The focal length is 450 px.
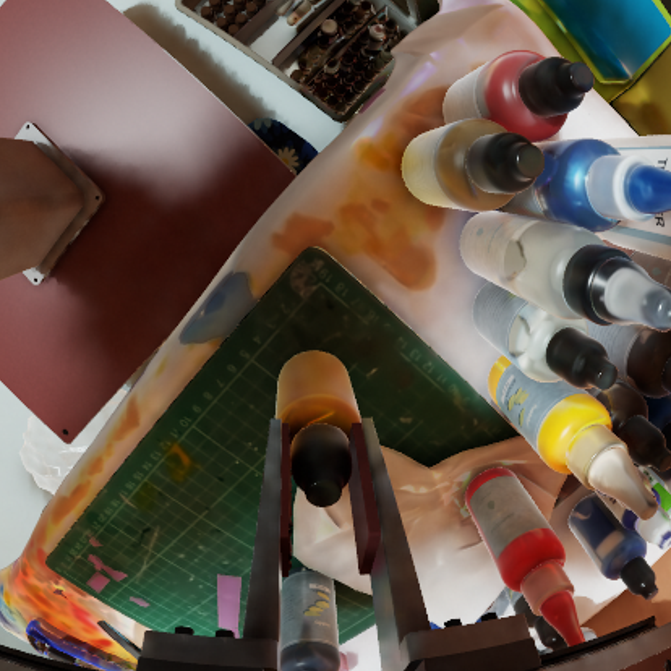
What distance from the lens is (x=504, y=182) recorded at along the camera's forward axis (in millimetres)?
120

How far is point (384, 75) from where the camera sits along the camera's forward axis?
0.730m

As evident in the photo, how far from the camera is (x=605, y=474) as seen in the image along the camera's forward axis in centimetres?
13.9

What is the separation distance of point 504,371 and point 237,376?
132 mm

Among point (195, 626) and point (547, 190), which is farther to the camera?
point (195, 626)

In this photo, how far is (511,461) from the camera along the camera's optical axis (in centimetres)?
23.8

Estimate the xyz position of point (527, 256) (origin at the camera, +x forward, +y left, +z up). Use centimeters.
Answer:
(14.1, -6.5, 2.6)

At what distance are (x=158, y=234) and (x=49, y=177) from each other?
169mm

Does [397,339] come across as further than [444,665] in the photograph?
Yes

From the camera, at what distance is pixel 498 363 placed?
8.74 inches

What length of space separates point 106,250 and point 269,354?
1.549 ft

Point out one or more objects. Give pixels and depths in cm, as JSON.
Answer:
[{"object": "red paint bottle", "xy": [506, 511], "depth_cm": 21.0}]

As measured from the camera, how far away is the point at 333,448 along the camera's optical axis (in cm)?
13.0

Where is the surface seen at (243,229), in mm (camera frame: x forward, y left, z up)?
(575, 120, 141)

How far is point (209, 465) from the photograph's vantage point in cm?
23.0

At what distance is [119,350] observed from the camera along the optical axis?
24.13 inches

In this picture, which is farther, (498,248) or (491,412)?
(491,412)

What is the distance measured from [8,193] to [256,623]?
0.469 metres
